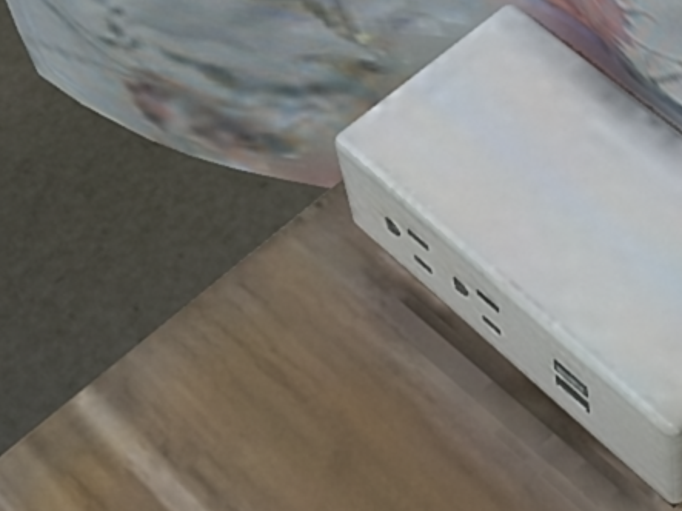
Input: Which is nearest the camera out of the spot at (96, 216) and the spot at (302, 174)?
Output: The spot at (302, 174) is the nearer one.
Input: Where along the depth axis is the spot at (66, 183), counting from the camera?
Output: Somewhere near 5.9 feet.
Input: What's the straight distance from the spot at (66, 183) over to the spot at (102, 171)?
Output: Estimated: 0.1 feet.
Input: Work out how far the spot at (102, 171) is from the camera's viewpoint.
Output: Around 5.9 feet.
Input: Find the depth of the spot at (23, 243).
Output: Depth: 5.8 feet.
